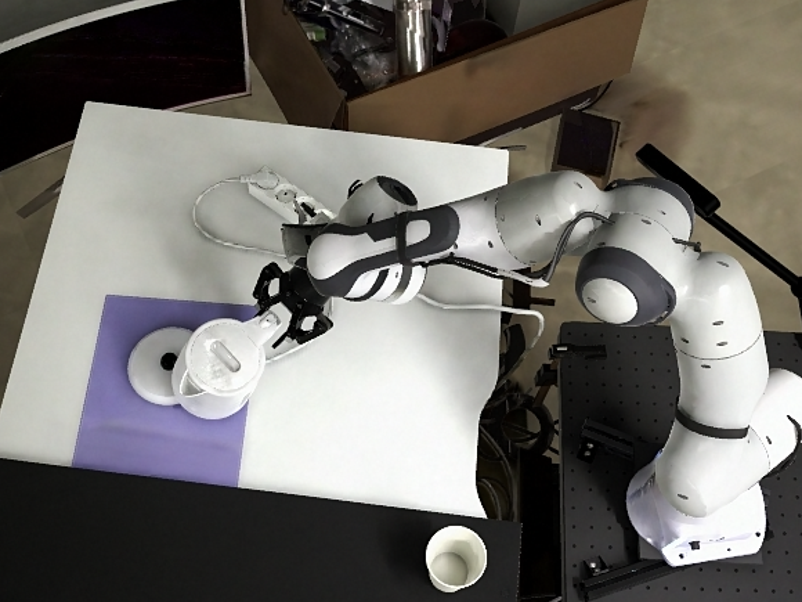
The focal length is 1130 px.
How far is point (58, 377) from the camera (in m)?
1.855
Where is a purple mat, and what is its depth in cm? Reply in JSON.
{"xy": [123, 440], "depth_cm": 181.5}
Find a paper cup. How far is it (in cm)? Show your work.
Pixel: (450, 558)
Edge pixels: (443, 528), (467, 586)
Size in the image = √((467 − 443)² + (586 − 528)²) = 63 px
True size ≈ 9.2 cm
Distance from the camera = focal length × true size ÷ size in the image = 1130 × 9.2 ÷ 63 = 165.0 cm
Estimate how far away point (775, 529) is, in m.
1.842
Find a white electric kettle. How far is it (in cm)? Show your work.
Pixel: (224, 388)
Edge pixels: (188, 340), (260, 376)
Size in the image = √((260 − 188)² + (376 − 340)²) = 80 px
True size ≈ 12.2 cm
Distance from the camera = focal length × true size ÷ size in the image = 1130 × 12.2 ÷ 80 = 172.3 cm
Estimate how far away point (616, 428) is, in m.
1.898
